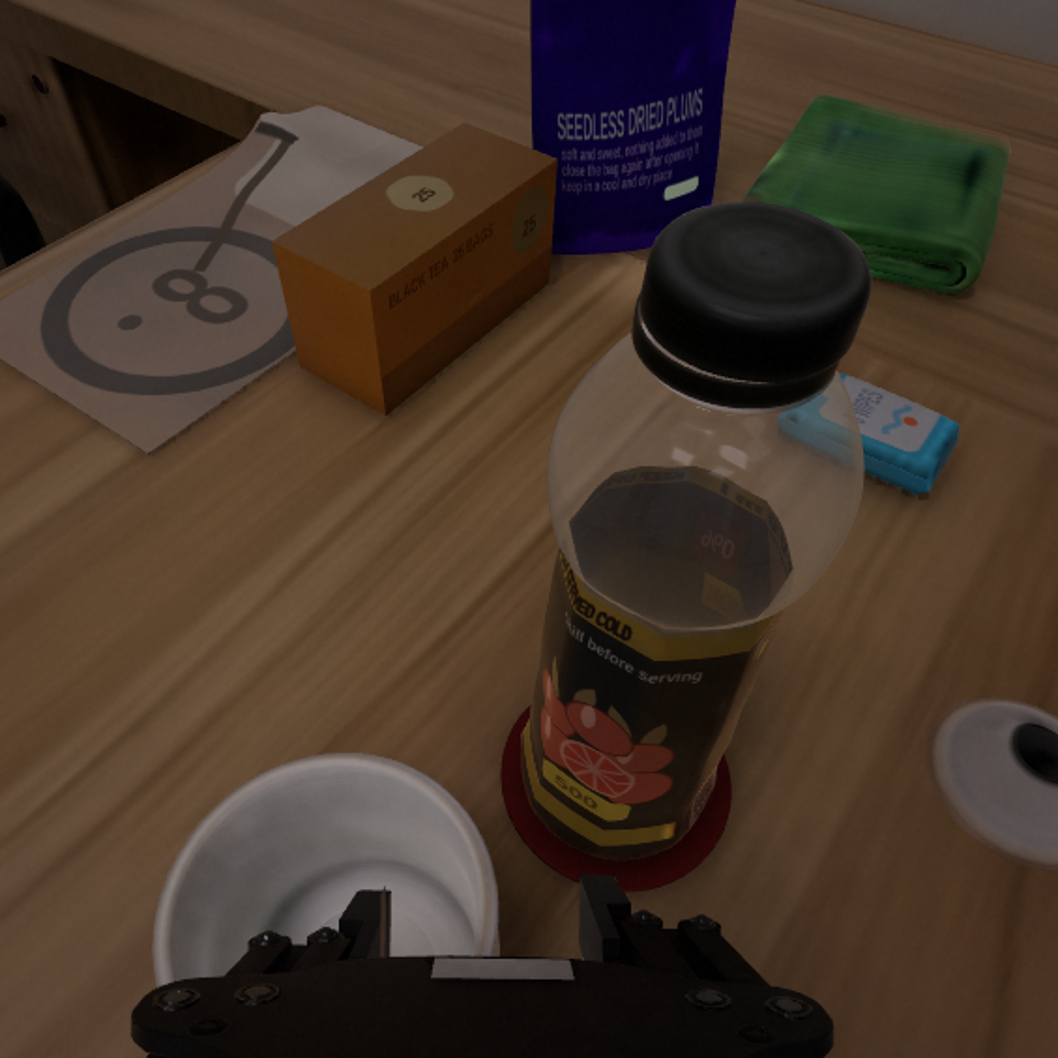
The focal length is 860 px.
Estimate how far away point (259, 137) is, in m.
0.617
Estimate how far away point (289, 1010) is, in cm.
11.0
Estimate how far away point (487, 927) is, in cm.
22.1
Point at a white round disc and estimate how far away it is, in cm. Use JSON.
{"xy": [1055, 813], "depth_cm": 33.6}
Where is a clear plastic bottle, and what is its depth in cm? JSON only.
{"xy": [714, 536], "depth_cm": 17.2}
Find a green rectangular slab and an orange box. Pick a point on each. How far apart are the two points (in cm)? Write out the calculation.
Green rectangular slab: at (942, 195), depth ≈ 53.8 cm
Orange box: at (433, 255), depth ≈ 42.7 cm
Difference in the image plane ≈ 32.4 cm
Depth difference = 53.8 - 42.7 = 11.1 cm
Total distance = √(difference in the image plane² + depth difference²) = √(32.4² + 11.1²) = 34.2 cm
